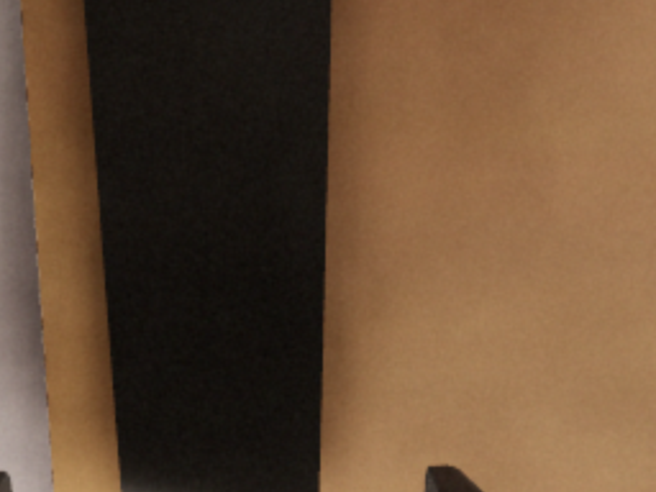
**does the black strip at column 180, row 14 sit further than 7 centimetres away from the lens
(yes/no)**
yes

**does point column 526, row 203 sit further than 23 centimetres away from the lens
(yes/no)**
no

**does point column 380, row 311 sit further than 9.4 centimetres away from the lens
(yes/no)**
yes

**does point column 357, row 431 sit further than 9.1 centimetres away from the lens
(yes/no)**
yes

**does point column 488, row 459 sit further than 20 centimetres away from the lens
(yes/no)**
no

**does point column 288, row 142 sit further than 20 centimetres away from the lens
(yes/no)**
no

**In this picture, how far from the camera is point column 485, row 65?**
11.8 centimetres

